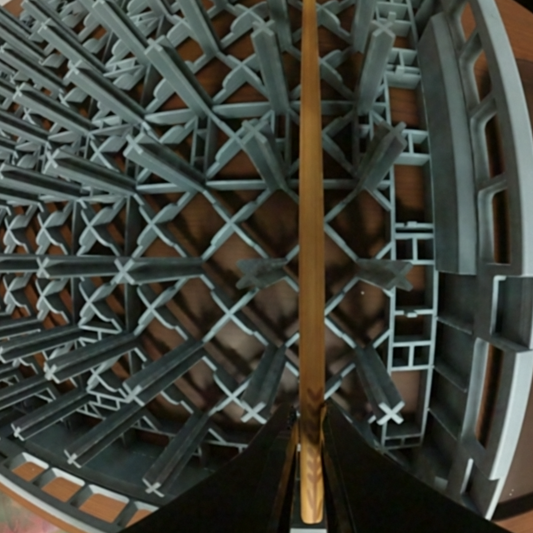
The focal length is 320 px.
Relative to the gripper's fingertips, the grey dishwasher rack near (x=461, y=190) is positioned 78 millimetres right, 68 millimetres up and 76 millimetres forward.
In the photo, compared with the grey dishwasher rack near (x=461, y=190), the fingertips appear lower.
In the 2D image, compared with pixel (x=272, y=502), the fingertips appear higher.
